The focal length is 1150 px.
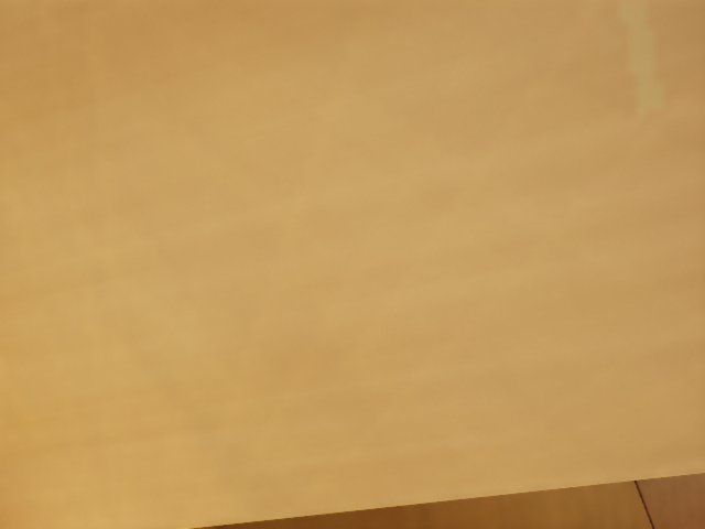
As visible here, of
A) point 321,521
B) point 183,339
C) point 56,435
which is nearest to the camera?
point 183,339

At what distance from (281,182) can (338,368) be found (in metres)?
0.038

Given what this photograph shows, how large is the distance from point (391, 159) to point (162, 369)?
69 millimetres

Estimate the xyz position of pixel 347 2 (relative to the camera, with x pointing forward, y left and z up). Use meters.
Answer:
(0.167, 0.001, 0.038)

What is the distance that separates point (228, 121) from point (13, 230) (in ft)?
0.172

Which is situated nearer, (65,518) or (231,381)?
(231,381)

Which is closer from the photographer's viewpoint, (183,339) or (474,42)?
(474,42)

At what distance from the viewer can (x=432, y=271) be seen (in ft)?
0.621

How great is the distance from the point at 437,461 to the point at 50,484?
0.089 m

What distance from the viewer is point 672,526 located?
2.551 feet

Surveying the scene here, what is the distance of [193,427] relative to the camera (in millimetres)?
226

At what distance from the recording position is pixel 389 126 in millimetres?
176

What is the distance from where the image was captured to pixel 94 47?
0.184 meters

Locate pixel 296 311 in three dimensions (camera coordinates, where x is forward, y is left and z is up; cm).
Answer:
(20.2, 1.0, -0.8)

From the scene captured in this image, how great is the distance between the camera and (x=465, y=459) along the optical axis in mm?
210

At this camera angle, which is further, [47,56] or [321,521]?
[321,521]

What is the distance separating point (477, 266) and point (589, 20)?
0.149ft

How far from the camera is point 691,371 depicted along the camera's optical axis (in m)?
0.186

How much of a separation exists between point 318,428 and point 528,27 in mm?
90

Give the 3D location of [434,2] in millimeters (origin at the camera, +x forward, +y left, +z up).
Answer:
(163, -12, 37)

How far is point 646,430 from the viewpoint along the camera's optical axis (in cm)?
19.5

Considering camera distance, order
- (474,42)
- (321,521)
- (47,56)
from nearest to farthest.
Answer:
(474,42) → (47,56) → (321,521)

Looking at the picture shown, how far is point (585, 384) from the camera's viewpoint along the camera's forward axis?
0.193 m
